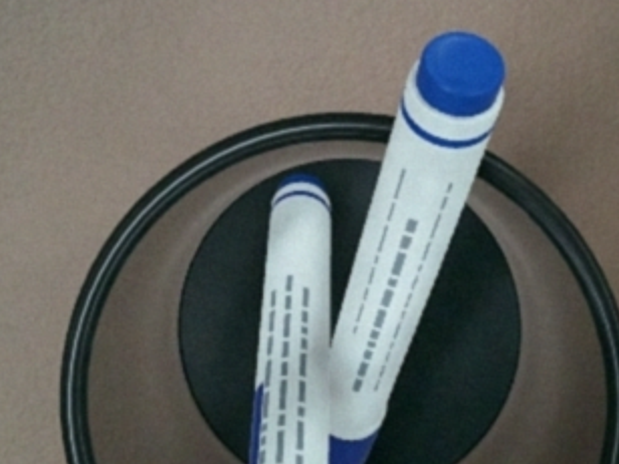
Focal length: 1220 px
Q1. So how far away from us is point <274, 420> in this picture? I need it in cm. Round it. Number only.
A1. 21

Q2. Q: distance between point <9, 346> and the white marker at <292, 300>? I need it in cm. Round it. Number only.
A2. 9

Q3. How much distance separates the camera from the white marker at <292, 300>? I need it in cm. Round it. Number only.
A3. 24

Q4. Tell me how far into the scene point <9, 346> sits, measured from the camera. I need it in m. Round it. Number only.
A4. 0.29

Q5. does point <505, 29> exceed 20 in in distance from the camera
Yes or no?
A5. no

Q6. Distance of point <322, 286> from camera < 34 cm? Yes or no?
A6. yes

